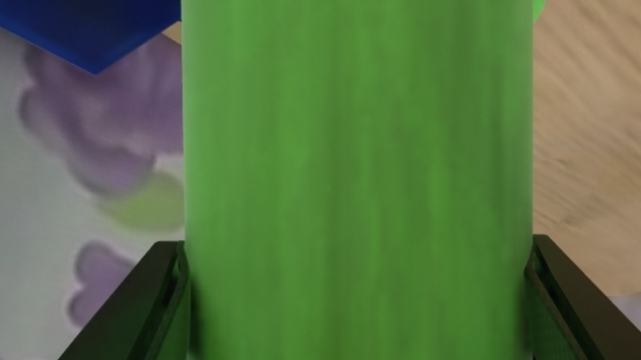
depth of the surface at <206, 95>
Its depth is about 10.9 centimetres.
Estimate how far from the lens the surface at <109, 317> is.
9.2 centimetres.
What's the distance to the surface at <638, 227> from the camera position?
It's roughly 46.7 centimetres from the lens.
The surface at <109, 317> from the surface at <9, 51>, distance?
Close to 20.4 centimetres.
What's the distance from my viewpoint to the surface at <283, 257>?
I'd estimate 9.1 centimetres.
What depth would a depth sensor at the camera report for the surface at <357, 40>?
Close to 10.0 centimetres.
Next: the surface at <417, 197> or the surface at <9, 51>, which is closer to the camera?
That would be the surface at <417, 197>.
